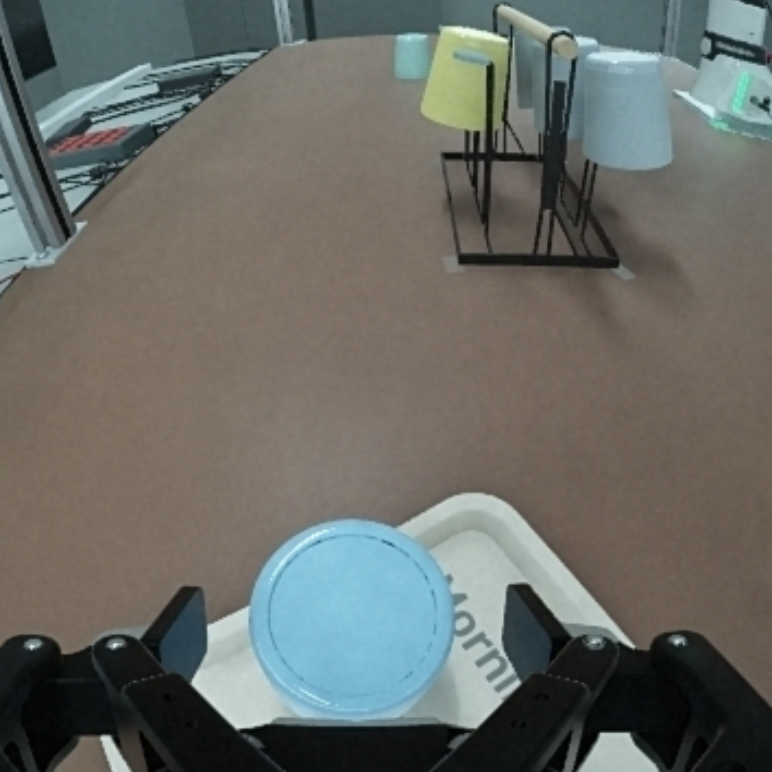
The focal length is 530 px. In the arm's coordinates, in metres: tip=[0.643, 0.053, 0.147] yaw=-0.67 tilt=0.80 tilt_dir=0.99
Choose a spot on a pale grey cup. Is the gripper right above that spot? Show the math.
Pale grey cup: pixel (629, 79)
Going straight down, the gripper lands at: (368, 656)
Gap right in the picture ≈ 0.198 m
Gap up in the picture ≈ 0.295 m
Picture right, in the arm's axes = (cos(yaw), sin(yaw)) = (cos(-0.67), sin(-0.67)) = (0.784, -0.621)
Picture up, in the arm's axes = (-sin(yaw), cos(yaw)) = (0.621, 0.784)
Move = gap right * picture right + gap up * picture up = 0.198 * (0.784, -0.621) + 0.295 * (0.621, 0.784) = (0.338, 0.108) m
Goal = tip + move = (0.643, 0.053) + (0.338, 0.108) = (0.981, 0.161) m
Length of the move = sqrt(0.338^2 + 0.108^2) = 0.355 m
Lined up (within 0.02 m)? 0.355 >= 0.02, so no
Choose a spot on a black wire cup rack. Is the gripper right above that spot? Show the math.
Black wire cup rack: pixel (550, 131)
Going straight down, the gripper lands at: (368, 656)
Gap right in the picture ≈ 0.139 m
Gap up in the picture ≈ 0.288 m
Picture right, in the arm's axes = (cos(yaw), sin(yaw)) = (cos(-0.67), sin(-0.67)) = (0.784, -0.621)
Picture up, in the arm's axes = (-sin(yaw), cos(yaw)) = (0.621, 0.784)
Move = gap right * picture right + gap up * picture up = 0.139 * (0.784, -0.621) + 0.288 * (0.621, 0.784) = (0.288, 0.139) m
Goal = tip + move = (0.643, 0.053) + (0.288, 0.139) = (0.931, 0.192) m
Length of the move = sqrt(0.288^2 + 0.139^2) = 0.320 m
Lined up (within 0.02 m)? 0.320 >= 0.02, so no
